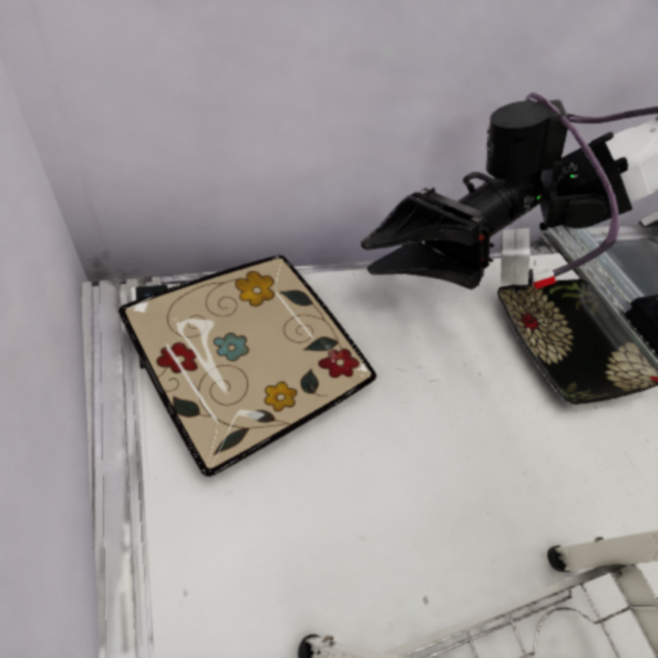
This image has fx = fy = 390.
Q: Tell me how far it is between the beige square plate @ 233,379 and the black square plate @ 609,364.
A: approx. 0.529 m
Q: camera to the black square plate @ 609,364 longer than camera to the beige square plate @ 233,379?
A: yes
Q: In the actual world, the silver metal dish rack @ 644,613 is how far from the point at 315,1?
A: approx. 0.596 m
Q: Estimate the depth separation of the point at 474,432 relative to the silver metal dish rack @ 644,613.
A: approx. 0.131 m
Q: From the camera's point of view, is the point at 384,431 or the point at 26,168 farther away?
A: the point at 384,431
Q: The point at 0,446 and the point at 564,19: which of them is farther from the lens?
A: the point at 564,19
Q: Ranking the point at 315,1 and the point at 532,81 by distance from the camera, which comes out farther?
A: the point at 532,81
